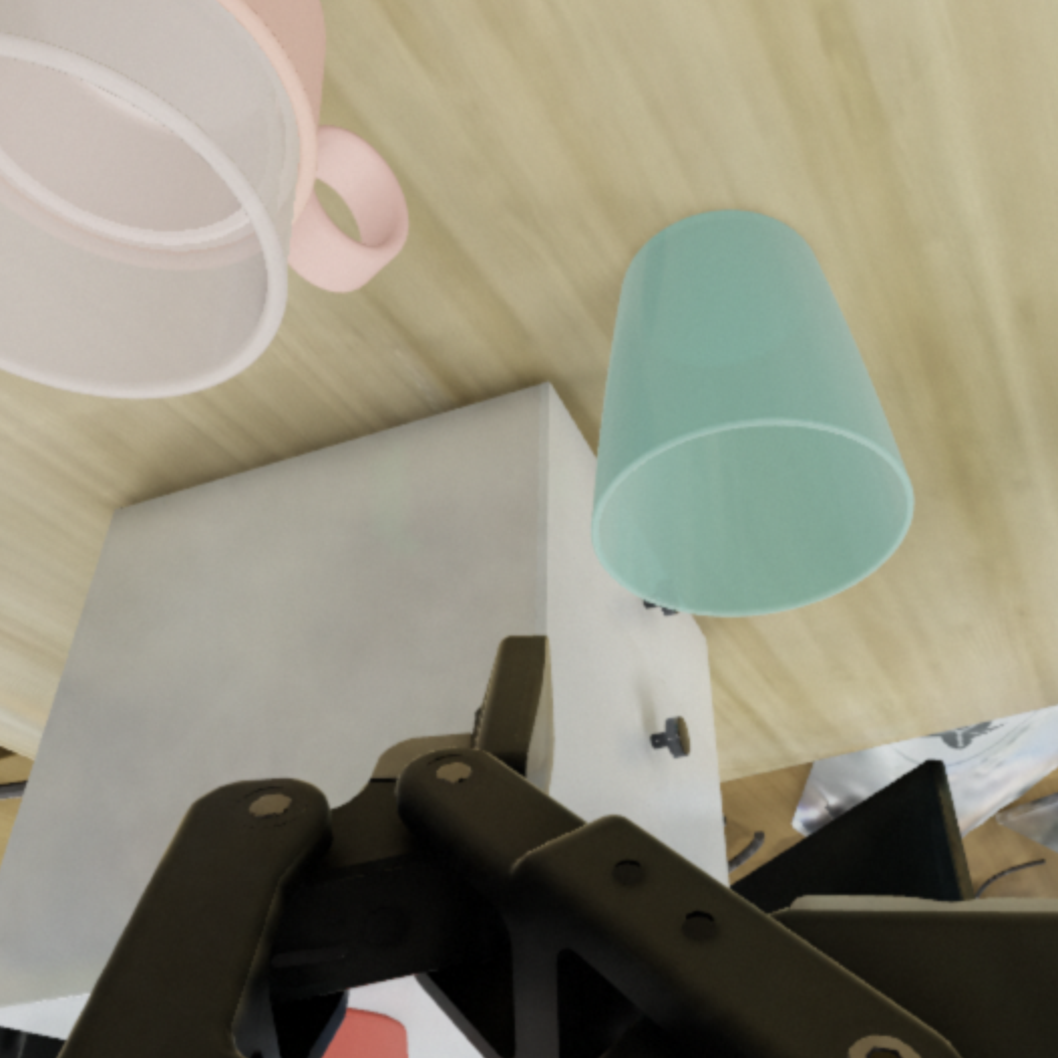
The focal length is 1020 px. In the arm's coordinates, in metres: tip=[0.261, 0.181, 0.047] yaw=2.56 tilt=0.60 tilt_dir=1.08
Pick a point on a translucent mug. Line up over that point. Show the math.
Translucent mug: pixel (155, 145)
Going straight down, the gripper lands at: (740, 152)
Error right in the picture ≈ -0.119 m
Error up in the picture ≈ 0.030 m
Picture right, in the arm's axes = (cos(yaw), sin(yaw)) = (cos(2.56), sin(2.56)) = (-0.836, 0.549)
Picture up, in the arm's axes = (-sin(yaw), cos(yaw)) = (-0.549, -0.836)
Move = error right × picture right + error up × picture up = -0.119 × (-0.836, 0.549) + 0.030 × (-0.549, -0.836) = (0.083, -0.090) m
Goal = tip + move = (0.261, 0.181) + (0.083, -0.090) = (0.344, 0.091) m
Distance to move = √(0.083² + (-0.090)²) = 0.122 m
Lined up before moving (within 0.02 m)? 0.122 ≥ 0.02, so no
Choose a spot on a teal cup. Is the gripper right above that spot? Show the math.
Teal cup: pixel (803, 465)
Going straight down, the gripper lands at: (740, 152)
Error right in the picture ≈ 0.020 m
Error up in the picture ≈ -0.066 m
Picture right, in the arm's axes = (cos(yaw), sin(yaw)) = (cos(2.56), sin(2.56)) = (-0.836, 0.549)
Picture up, in the arm's axes = (-sin(yaw), cos(yaw)) = (-0.549, -0.836)
Move = error right × picture right + error up × picture up = 0.020 × (-0.836, 0.549) + (-0.066) × (-0.549, -0.836) = (0.020, 0.066) m
Goal = tip + move = (0.261, 0.181) + (0.020, 0.066) = (0.281, 0.247) m
Distance to move = √(0.020² + 0.066²) = 0.069 m
Lined up (within 0.02 m)? 0.069 ≥ 0.02, so no
